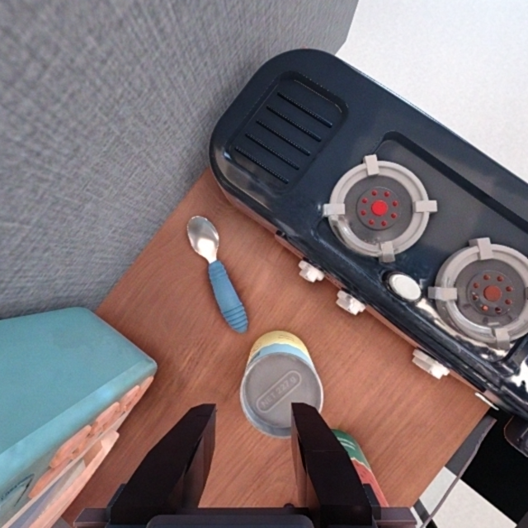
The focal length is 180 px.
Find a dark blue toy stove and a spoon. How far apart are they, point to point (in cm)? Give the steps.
Dark blue toy stove: pixel (308, 148), depth ~ 16.7 cm
Spoon: pixel (228, 305), depth ~ 19.0 cm
Difference across the image ~ 16.6 cm
Depth difference = 19.0 - 16.7 = 2.3 cm
Total distance = sqrt(difference across the image**2 + depth difference**2) = sqrt(16.6**2 + 2.3**2) = 16.8 cm
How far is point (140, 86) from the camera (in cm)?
12.0
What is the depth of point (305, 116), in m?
0.168
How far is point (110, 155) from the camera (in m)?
0.132
